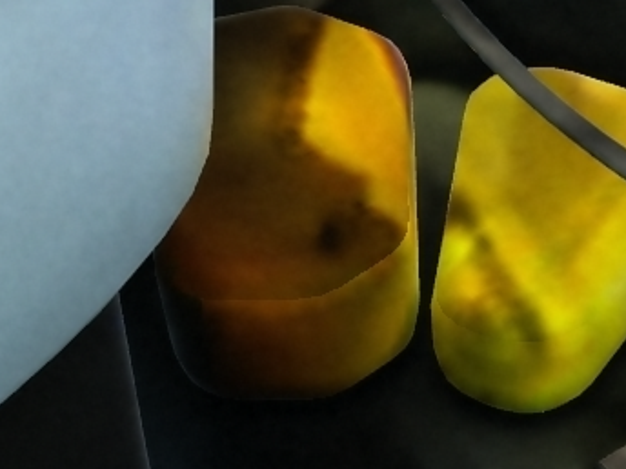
Let me know the depth of the spot at pixel <344, 189>. Answer in m. About 0.159 meters
how much deeper in the frame is the spot at pixel <264, 308> than the spot at pixel <84, 75>
Answer in m. About 0.072 meters
The spot at pixel <521, 166> is how far from the camera? Answer in m. About 0.168 meters
Measure the straight-line distance from the spot at pixel <339, 100> to the spot at pixel <84, 75>. Answer in m. About 0.089 meters
Which one is farther, camera-wise: the spot at pixel <339, 100> or the spot at pixel <137, 42>? The spot at pixel <339, 100>
how far away is the spot at pixel <521, 166> from the spot at pixel <344, 189>
Answer in m. About 0.020 meters
How much distance separates the camera from the spot at pixel <372, 353>? Answer in m. About 0.162 meters
